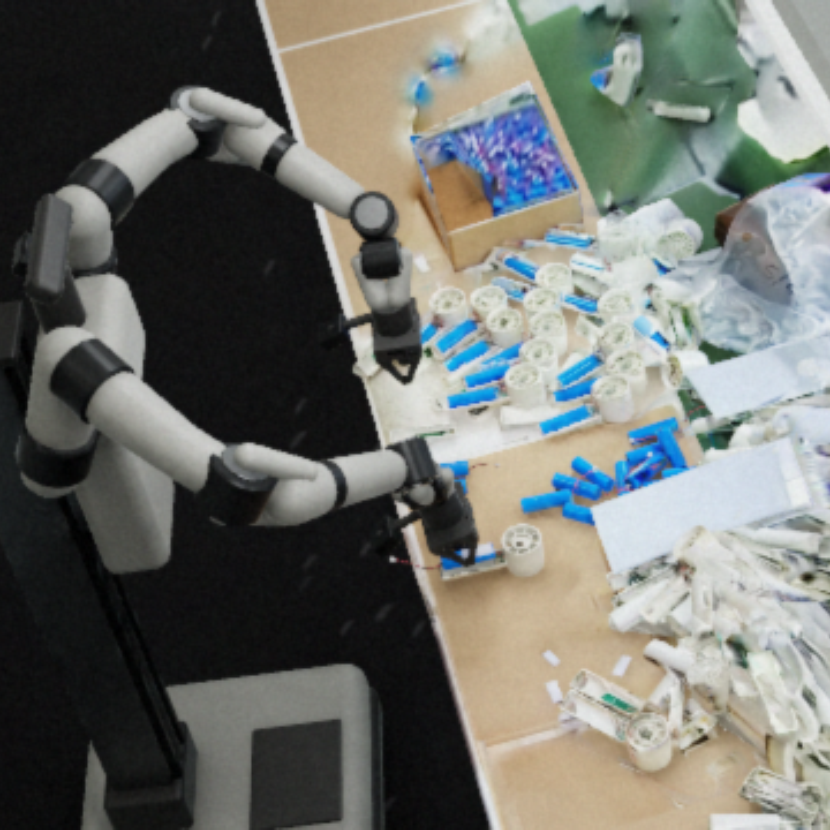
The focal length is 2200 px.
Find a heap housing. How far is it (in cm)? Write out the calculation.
Location: (713, 674)
Opposite edges: (701, 735), (711, 657)
Apparent span = √((711 − 701)² + (735 − 657)²) = 79 px
Physical span ≈ 10.4 cm
Depth = focal length × physical span ÷ apparent span = 2200 × 10.4 ÷ 79 = 289.6 cm
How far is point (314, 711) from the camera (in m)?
3.65
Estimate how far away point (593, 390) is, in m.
3.23
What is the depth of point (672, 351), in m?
3.28
